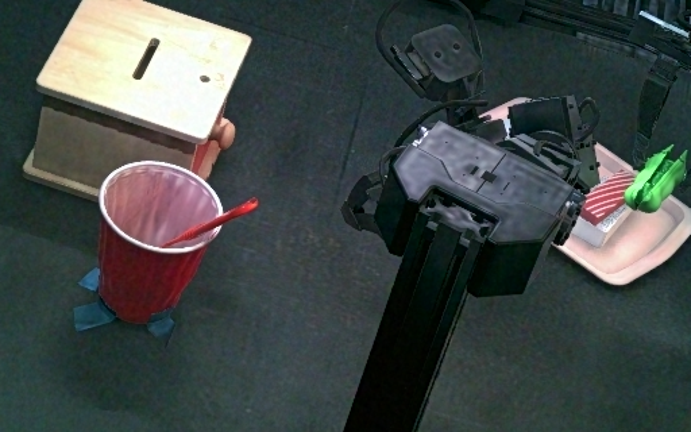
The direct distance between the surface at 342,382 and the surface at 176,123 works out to 25 cm.
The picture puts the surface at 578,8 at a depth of 212 cm.
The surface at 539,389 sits 173 cm from the camera.
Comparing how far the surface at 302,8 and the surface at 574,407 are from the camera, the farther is the surface at 302,8.
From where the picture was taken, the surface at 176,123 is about 170 cm away.
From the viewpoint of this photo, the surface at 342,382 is 169 cm away.
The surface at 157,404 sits 162 cm from the camera.
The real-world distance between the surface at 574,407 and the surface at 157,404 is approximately 35 cm.
